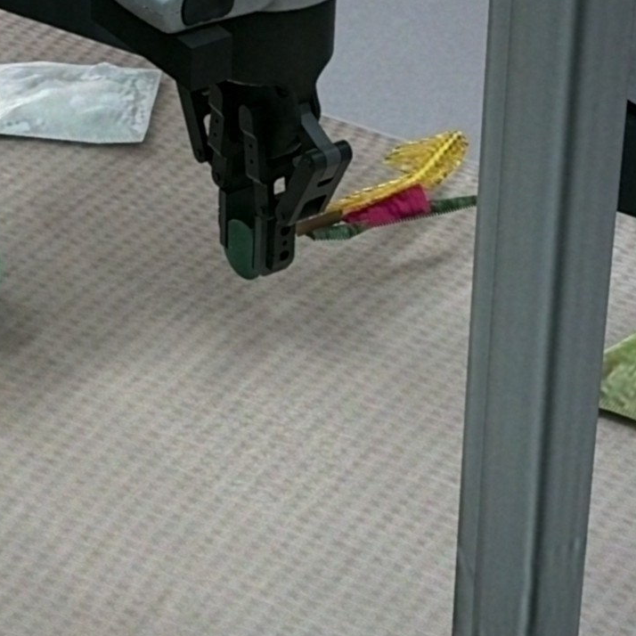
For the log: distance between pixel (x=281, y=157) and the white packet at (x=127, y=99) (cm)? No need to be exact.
About 27 cm.
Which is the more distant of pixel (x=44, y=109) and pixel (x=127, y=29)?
Pixel (x=44, y=109).
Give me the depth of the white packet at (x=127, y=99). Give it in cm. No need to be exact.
About 213 cm.
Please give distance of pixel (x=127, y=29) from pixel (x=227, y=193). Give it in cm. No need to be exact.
About 14 cm.
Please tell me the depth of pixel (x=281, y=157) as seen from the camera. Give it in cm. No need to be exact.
About 188 cm.
